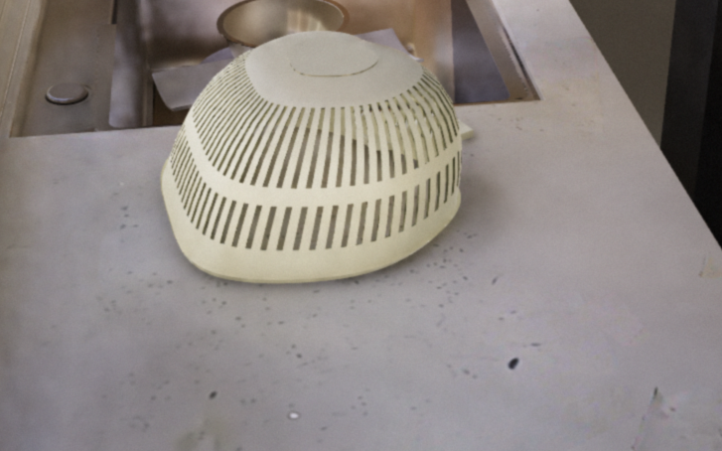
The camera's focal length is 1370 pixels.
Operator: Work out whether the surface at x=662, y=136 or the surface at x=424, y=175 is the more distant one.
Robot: the surface at x=662, y=136
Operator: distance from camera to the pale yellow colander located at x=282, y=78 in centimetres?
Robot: approximately 96.5 cm
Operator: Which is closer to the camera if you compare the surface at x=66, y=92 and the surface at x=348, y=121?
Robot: the surface at x=348, y=121
